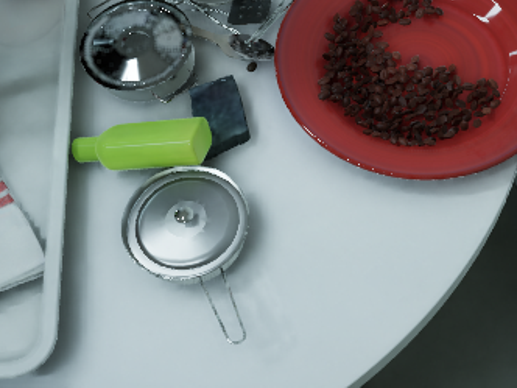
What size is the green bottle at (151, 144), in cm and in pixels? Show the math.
Actual span ~ 11.8 cm
Endpoints: (72, 151), (211, 139)
Apparent span = sqrt((211 - 72)**2 + (151 - 139)**2) = 140 px
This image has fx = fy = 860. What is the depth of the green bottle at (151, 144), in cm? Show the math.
Distance from the camera = focal length * actual span / apparent span = 860 * 11.8 / 140 = 72.5 cm
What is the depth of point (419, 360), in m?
1.391
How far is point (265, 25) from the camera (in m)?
0.812
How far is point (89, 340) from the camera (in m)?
0.656
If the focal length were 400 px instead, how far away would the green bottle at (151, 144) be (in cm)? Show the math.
Distance from the camera = focal length * actual span / apparent span = 400 * 11.8 / 140 = 33.7 cm
